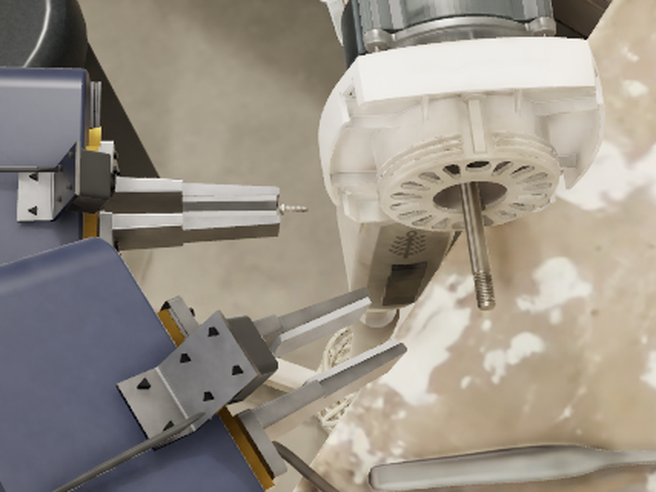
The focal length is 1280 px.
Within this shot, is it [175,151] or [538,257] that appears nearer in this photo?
[538,257]

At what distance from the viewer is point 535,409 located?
64.7cm

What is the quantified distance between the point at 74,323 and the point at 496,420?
26.7 cm

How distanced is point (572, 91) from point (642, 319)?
0.183 metres

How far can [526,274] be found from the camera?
673 millimetres

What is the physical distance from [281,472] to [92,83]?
0.984 feet

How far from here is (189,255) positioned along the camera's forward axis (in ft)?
5.087

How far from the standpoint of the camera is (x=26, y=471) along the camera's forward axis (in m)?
0.416

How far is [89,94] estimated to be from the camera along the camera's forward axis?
673 millimetres

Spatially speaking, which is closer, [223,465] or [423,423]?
[223,465]

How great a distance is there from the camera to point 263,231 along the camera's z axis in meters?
0.653

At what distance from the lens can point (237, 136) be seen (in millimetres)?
1609

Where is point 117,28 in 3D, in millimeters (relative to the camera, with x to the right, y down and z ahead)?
(-274, -283, 1660)

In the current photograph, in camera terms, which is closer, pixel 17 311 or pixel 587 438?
pixel 17 311

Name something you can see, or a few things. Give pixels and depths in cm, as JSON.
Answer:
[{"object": "grey toothbrush", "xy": [553, 455], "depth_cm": 62.9}]

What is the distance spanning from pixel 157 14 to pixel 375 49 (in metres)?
1.185

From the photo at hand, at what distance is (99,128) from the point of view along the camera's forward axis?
2.169ft

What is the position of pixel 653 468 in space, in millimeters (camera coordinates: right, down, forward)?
(163, 111, 638)
